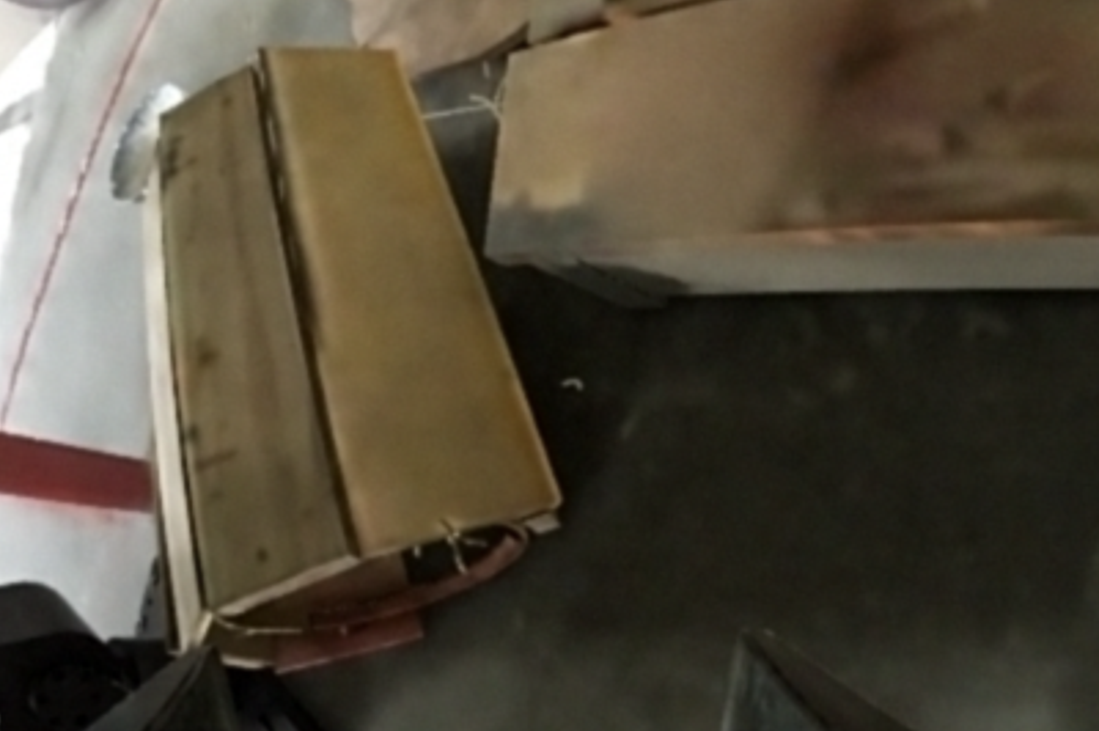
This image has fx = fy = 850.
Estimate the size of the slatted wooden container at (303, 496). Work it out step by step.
Physical size ≈ 25.8 cm
Edges: (324, 46), (367, 650)
Size in the image = sqrt((367 - 324)^2 + (650 - 46)^2) = 606 px
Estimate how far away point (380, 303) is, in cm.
27.5
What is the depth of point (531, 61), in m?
0.257
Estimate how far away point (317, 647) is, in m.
0.353
